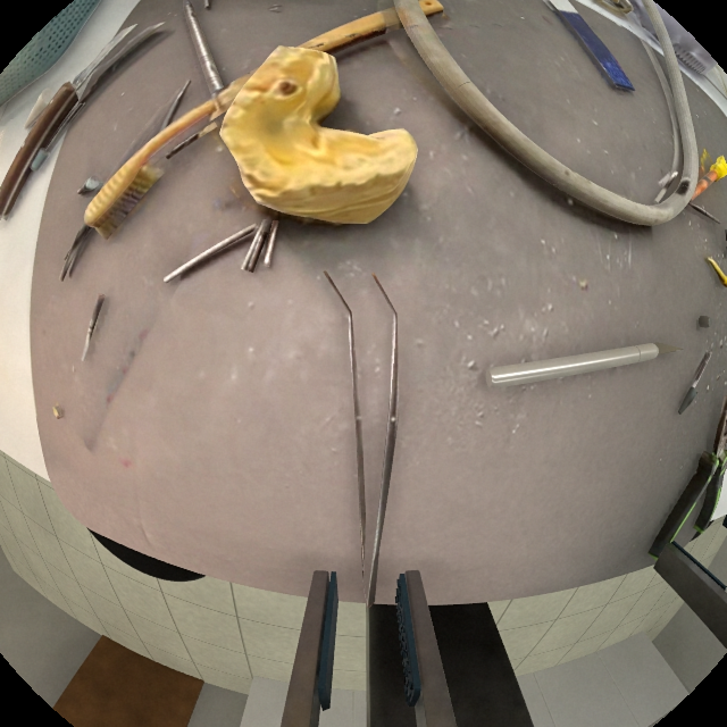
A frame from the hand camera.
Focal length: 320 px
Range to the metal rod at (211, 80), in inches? 3.3 inches
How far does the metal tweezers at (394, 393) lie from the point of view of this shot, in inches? 4.2 inches
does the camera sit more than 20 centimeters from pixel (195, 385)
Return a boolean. False
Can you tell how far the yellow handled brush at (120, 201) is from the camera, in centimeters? 8.7 centimeters
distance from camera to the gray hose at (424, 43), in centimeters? 7.4 centimeters
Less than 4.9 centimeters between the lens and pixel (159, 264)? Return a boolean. False
